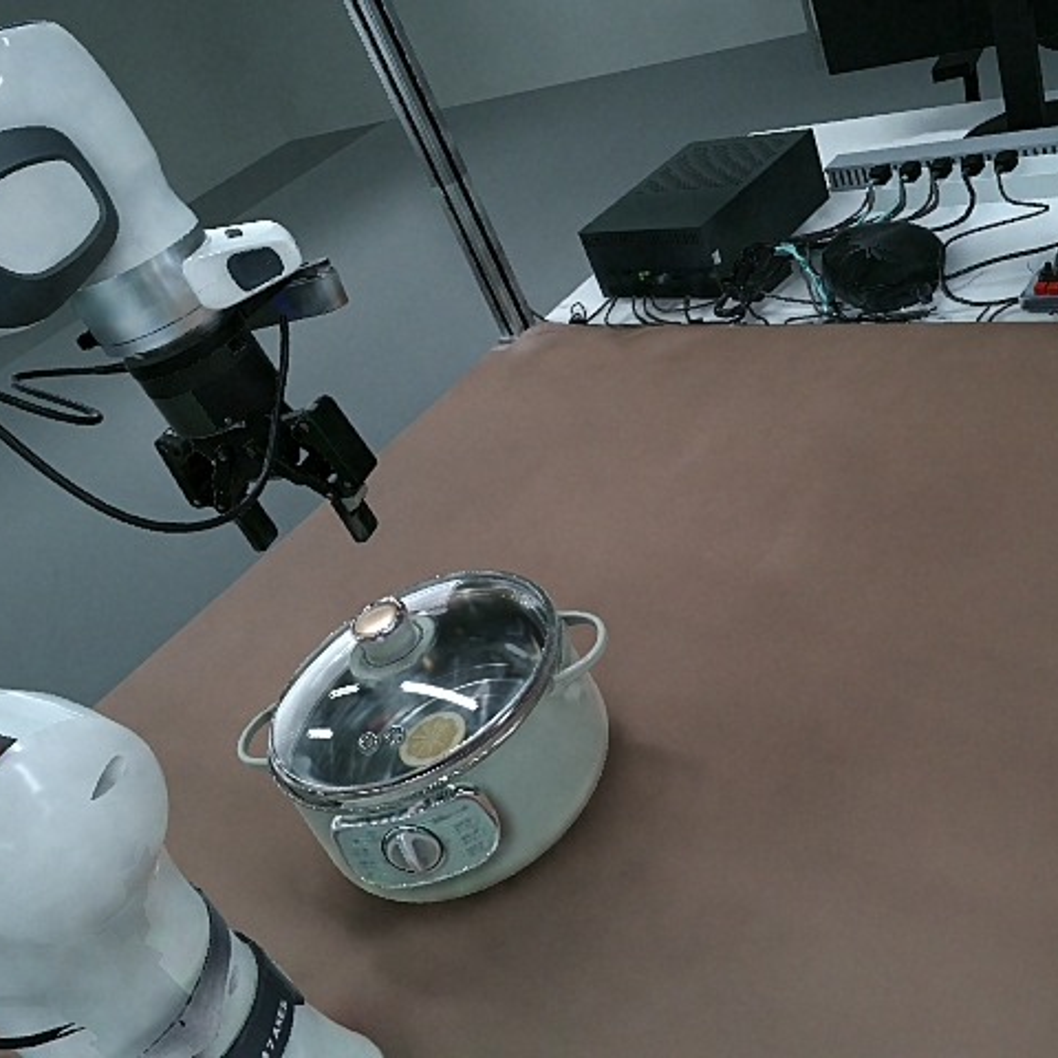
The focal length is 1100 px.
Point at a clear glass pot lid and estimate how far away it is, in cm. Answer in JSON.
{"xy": [479, 673], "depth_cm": 78.4}
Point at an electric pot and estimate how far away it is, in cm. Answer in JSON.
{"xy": [373, 845], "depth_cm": 76.1}
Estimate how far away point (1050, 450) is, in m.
0.996
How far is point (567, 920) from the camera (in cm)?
77.5
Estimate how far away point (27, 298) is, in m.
0.541
